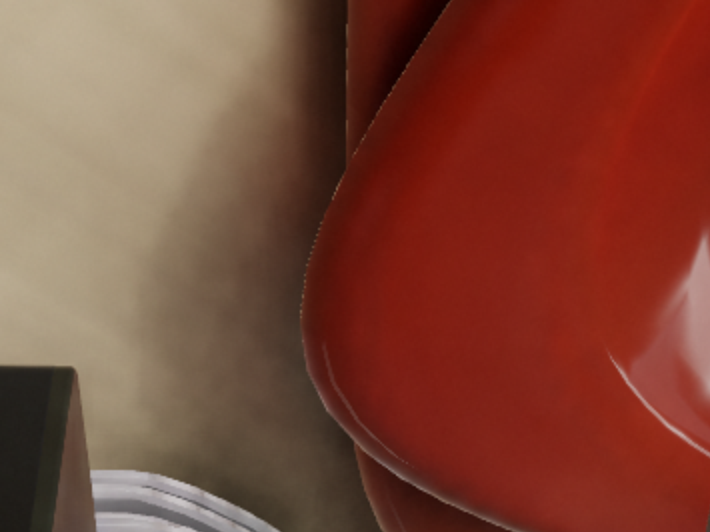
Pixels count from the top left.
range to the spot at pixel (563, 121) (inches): 6.5
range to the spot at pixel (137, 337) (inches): 7.7
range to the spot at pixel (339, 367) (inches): 7.0
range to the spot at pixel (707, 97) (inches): 7.2
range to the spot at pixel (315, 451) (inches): 8.4
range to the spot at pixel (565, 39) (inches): 6.3
